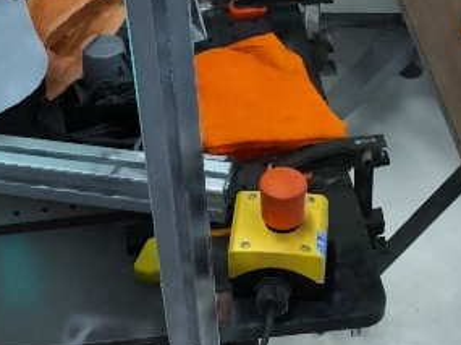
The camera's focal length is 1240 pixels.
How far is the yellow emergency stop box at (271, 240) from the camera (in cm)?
98.4
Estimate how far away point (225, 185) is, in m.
1.060
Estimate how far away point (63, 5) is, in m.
1.213
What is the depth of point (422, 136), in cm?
231.5
